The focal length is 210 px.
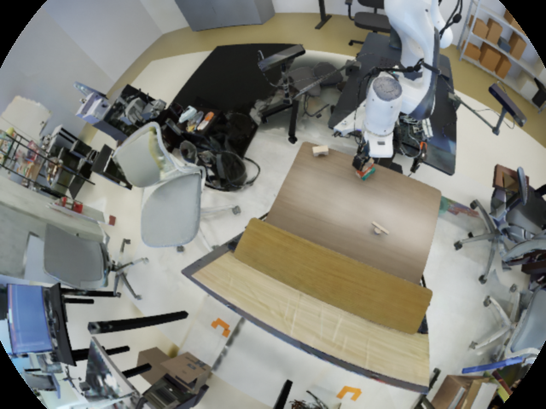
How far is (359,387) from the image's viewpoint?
98.5 cm

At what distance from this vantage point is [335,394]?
100.7 cm

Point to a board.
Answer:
[334, 336]

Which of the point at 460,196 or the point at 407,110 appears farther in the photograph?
the point at 460,196

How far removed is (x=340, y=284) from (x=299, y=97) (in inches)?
71.84

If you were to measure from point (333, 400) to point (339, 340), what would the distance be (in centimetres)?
122.3

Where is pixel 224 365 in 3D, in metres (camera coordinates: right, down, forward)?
(-0.370, 1.242, 1.253)

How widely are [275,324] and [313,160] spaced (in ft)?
2.036

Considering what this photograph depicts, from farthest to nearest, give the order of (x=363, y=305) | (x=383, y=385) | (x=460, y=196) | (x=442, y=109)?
(x=460, y=196) > (x=383, y=385) > (x=442, y=109) > (x=363, y=305)

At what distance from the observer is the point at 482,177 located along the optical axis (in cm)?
117.3

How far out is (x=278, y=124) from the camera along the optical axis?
5.914ft

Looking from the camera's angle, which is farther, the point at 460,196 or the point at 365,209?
the point at 460,196

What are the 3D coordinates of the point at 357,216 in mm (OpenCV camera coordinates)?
(307, 45, 718)

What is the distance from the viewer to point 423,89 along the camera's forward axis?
14.21 inches

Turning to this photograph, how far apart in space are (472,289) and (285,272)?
1559mm

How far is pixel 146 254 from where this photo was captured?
173.3 centimetres

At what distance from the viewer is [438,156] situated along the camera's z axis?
677 millimetres

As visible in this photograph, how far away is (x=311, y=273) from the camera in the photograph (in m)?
0.575
